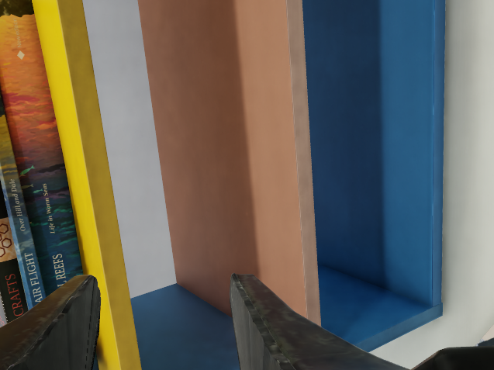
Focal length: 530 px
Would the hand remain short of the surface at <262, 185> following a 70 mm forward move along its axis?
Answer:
yep
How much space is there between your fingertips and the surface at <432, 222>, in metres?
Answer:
0.328 m
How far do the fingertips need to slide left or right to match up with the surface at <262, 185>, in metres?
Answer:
right 0.058 m
